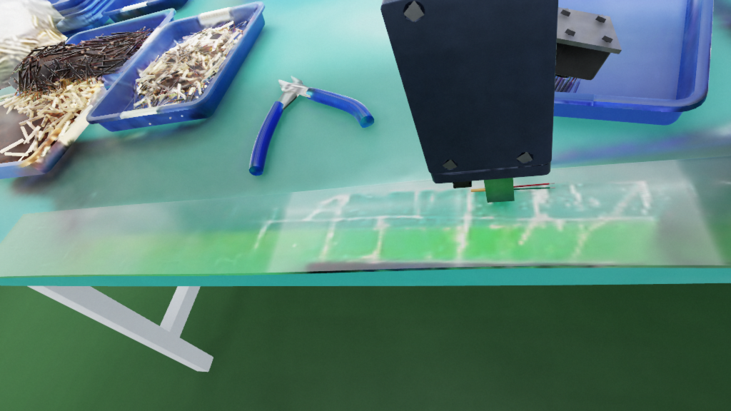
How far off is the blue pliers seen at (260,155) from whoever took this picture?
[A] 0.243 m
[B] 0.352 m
B
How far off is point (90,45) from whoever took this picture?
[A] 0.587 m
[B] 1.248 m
A
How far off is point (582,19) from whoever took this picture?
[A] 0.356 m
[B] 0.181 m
B
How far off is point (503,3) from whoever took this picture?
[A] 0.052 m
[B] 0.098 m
B
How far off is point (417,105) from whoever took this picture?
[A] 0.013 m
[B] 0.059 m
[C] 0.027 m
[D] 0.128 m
D
